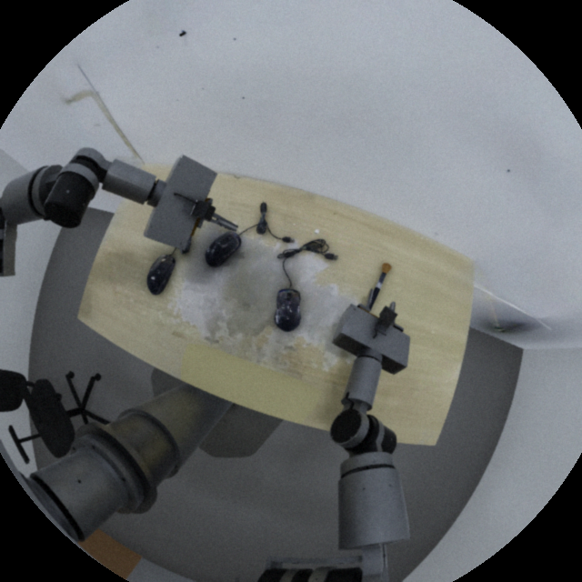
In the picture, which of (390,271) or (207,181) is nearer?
(207,181)

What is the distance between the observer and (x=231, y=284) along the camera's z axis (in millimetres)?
561

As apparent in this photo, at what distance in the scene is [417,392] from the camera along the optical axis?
519 mm

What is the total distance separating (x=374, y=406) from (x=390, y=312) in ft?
0.93

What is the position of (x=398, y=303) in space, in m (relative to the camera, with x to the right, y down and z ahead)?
(0.284, 0.032, 0.560)

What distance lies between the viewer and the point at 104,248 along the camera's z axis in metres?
0.57

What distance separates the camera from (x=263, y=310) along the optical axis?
551mm

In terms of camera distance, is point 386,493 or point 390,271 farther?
point 390,271

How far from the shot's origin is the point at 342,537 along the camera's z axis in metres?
0.15

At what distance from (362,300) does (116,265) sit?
725 mm

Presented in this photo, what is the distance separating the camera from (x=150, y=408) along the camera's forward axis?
339 millimetres

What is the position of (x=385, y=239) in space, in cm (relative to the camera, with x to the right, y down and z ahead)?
(26.1, -14.3, 59.0)

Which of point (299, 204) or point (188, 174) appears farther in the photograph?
point (299, 204)

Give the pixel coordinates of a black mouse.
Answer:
(160, 273)

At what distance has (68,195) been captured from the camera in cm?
17.1

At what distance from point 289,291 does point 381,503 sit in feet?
1.49

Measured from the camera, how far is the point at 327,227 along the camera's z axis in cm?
59.2
